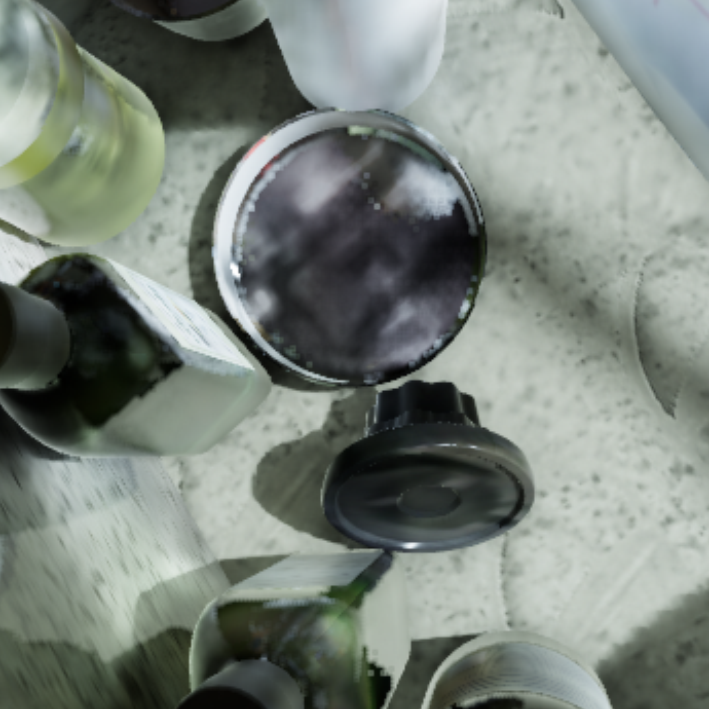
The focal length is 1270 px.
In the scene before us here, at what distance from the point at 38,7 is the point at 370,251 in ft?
0.66

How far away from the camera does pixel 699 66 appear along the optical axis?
1.690 feet

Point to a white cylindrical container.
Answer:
(336, 7)

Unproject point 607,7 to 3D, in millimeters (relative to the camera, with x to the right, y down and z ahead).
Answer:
(104, -144, 545)

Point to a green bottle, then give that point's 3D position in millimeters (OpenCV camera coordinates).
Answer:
(311, 673), at (-13, 94, 368)

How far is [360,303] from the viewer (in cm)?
59.1

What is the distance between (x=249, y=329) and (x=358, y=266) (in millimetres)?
59

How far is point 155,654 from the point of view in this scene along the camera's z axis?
44.4 centimetres

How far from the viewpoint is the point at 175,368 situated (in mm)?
418

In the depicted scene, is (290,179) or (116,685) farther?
(290,179)

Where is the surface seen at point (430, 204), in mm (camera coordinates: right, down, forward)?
(34, -69, 590)

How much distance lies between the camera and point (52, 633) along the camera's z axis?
372mm

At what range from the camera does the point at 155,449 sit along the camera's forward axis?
0.49 meters

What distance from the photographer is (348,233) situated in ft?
1.95

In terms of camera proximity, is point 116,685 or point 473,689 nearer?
point 116,685

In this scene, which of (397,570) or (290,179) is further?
(290,179)

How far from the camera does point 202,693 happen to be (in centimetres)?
31.5

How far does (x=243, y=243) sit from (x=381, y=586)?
0.652 ft

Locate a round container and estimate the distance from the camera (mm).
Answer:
(344,264), 593 mm

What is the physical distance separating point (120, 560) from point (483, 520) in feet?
0.56
